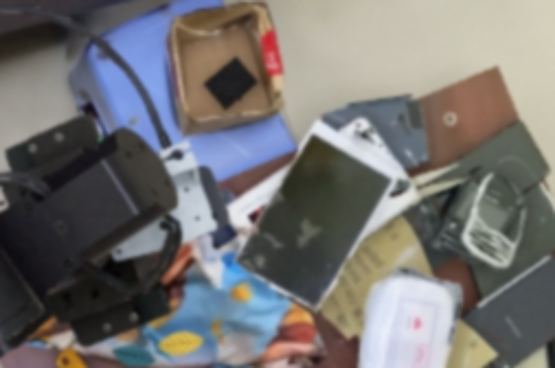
the screen at pixel [325, 209] end-to-end length: 0.17 metres.
the screen at pixel [325, 209] physical width: 0.10 metres.
